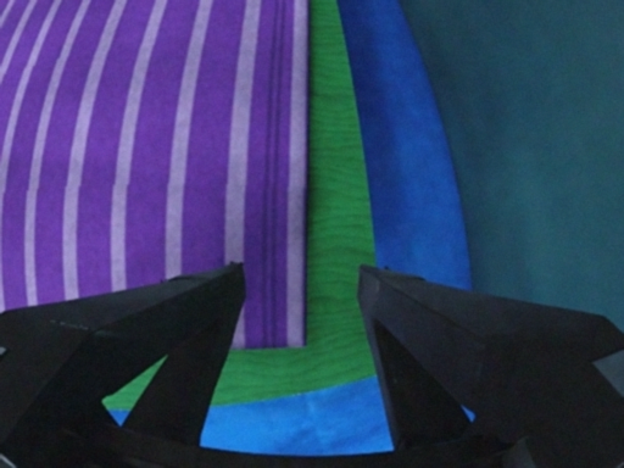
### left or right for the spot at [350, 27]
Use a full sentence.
Relative to the end effector, the spot at [350, 27] falls on the right.

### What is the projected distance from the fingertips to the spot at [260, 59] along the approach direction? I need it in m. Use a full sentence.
The spot at [260, 59] lies ahead of the gripper tips, along the gripper axis, by 0.058 m.

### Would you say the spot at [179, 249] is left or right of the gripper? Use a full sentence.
Compared with the jaws, the spot at [179, 249] is off to the left.

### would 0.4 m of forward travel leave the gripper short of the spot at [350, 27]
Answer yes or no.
No.

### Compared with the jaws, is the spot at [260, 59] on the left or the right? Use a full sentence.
For alignment with the spot at [260, 59], the direction of travel is left.

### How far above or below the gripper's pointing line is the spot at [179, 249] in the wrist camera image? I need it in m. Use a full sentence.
The gripper's vertical error to the spot at [179, 249], expressed in its own frame, is 0.002 m up.

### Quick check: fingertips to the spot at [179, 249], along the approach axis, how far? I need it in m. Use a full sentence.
Depth-wise, along the approach, the spot at [179, 249] lies in front of the fingers by 0.013 m.

